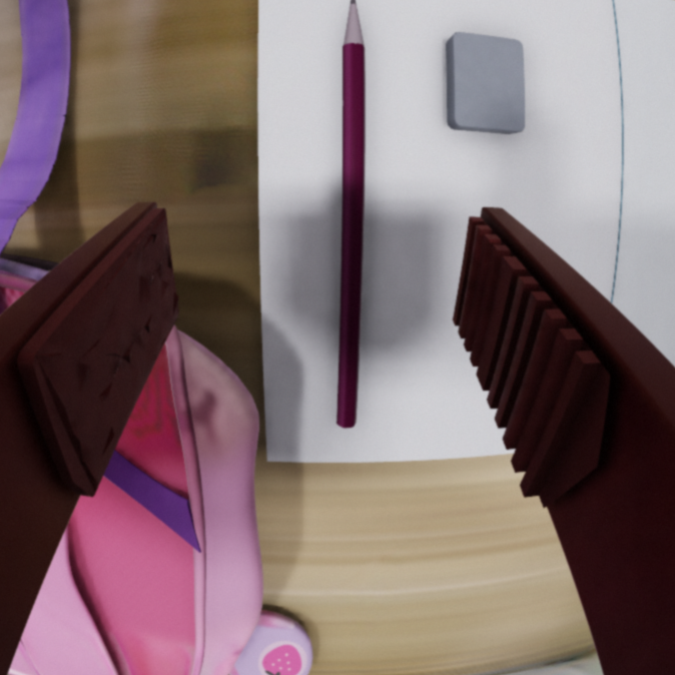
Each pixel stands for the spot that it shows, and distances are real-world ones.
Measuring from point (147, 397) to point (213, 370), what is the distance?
0.079 feet

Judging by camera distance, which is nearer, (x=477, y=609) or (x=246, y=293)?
(x=246, y=293)

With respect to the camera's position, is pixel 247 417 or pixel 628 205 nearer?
pixel 247 417

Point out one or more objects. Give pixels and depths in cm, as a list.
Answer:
- gray eraser [498,102]: 14.1 cm
- dark magenta pencil [352,120]: 14.6 cm

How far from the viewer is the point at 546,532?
229mm

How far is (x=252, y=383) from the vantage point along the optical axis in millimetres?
190

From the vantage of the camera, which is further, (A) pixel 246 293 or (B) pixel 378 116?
(A) pixel 246 293

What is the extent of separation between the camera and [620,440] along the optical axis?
37mm

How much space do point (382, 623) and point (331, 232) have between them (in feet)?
0.768

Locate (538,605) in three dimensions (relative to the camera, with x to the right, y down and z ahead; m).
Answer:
(0.134, 0.181, 0.255)

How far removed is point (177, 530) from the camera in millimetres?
151

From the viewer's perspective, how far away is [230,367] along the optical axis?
0.613 feet

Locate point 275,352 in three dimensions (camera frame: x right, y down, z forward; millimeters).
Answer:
(-24, 6, 181)

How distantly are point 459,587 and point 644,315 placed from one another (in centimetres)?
17.8

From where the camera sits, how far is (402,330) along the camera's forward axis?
0.589ft

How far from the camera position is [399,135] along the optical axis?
0.506 feet

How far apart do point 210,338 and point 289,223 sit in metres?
0.057

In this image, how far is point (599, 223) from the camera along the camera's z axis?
168 mm
